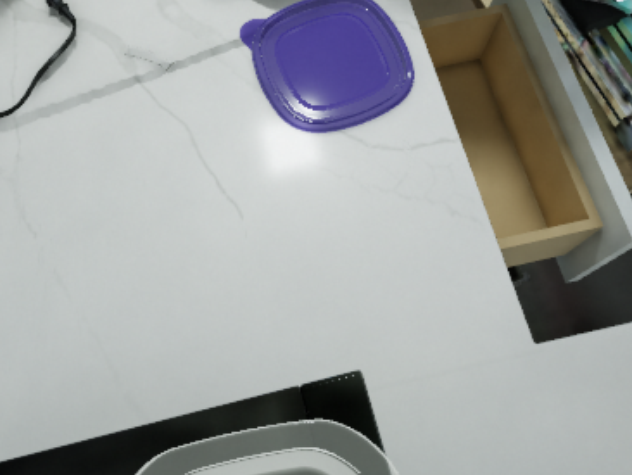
Question: What is the depth value of the point at (320, 277)? Answer in centimeters. Tell me briefly.
Answer: About 67.7cm.

Question: Where along the depth axis is the point at (216, 104), counting from the camera? Answer in centimeters. Tell me briefly.
Answer: The camera is 73.1cm from the point at (216, 104).

Question: Tell me the distance from the viewpoint to the purple plastic lid @ (363, 63). Answer in centimeters. Tell me briefly.
Answer: Somewhere near 74.8cm.

Question: what depth is the point at (558, 215) at
Answer in centimeters. Tell me briefly.
Answer: Close to 86.9cm.

Question: Out of the point at (266, 339) and the point at (560, 130), which is closer in? Tell me briefly.
Answer: That would be the point at (266, 339).

Question: How far does the point at (608, 168) lie from the point of view of this shot? Answer in centimeters. Tell me briefly.
Answer: Somewhere near 76.5cm.

Question: How far into the scene is the point at (563, 80), counting from the camera? Answer in centimeters. Tell me briefly.
Answer: The camera is 79.7cm from the point at (563, 80).

